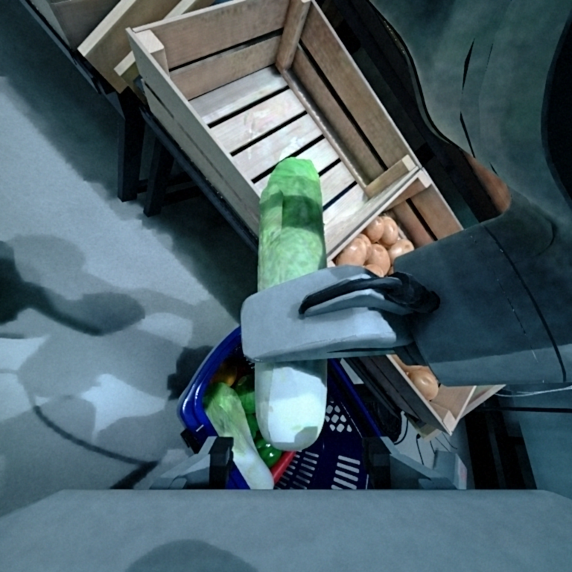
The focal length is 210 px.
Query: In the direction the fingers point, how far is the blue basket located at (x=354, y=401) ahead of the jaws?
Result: 38.4 cm
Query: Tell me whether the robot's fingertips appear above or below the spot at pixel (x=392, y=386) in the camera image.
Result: Below
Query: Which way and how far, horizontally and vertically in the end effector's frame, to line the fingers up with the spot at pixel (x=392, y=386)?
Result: 23.1 cm to the right and 9.9 cm down
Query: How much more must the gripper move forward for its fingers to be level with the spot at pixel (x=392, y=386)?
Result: 35.3 cm
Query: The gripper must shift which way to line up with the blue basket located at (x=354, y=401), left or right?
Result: Right
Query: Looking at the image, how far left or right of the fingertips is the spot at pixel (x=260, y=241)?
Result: 3.6 cm to the left
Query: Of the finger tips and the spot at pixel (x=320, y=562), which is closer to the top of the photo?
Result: The finger tips
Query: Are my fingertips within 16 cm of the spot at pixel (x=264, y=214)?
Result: No
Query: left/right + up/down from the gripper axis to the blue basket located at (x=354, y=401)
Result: 15.3 cm to the right and 14.5 cm down
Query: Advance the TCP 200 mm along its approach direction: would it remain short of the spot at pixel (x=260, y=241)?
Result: No
